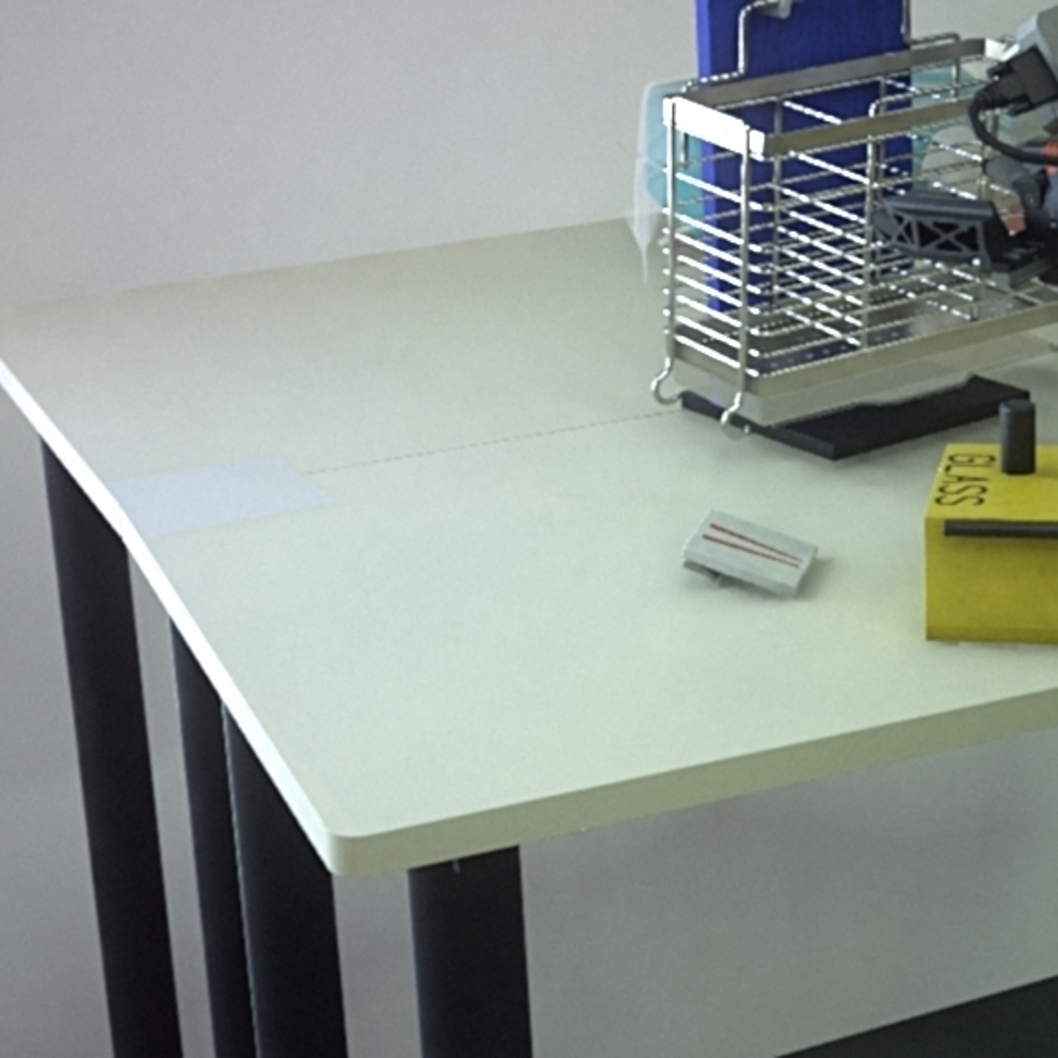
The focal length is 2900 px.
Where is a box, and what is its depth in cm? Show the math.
Location: (978, 535)
Endpoints: (1011, 642), (1015, 400)
Apparent size = √((1015 - 1011)² + (642 - 400)²) = 242 px
Physical size ≈ 9.8 cm
Distance = focal length × physical size / apparent size = 2900 × 9.8 / 242 = 117.4 cm
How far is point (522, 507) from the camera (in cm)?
132.1
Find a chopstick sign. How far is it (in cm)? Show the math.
Location: (774, 572)
Endpoints: (690, 537), (802, 577)
Apparent size = √((802 - 690)² + (577 - 537)²) = 119 px
Physical size ≈ 4.9 cm
Distance = focal length × physical size / apparent size = 2900 × 4.9 / 119 = 119.4 cm
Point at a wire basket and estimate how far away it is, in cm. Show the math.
Location: (834, 353)
Endpoints: (800, 69), (876, 403)
Apparent size = √((876 - 800)² + (403 - 69)²) = 343 px
Physical size ≈ 16.4 cm
Distance = focal length × physical size / apparent size = 2900 × 16.4 / 343 = 138.7 cm
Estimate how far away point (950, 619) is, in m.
1.136
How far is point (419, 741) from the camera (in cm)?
107.5
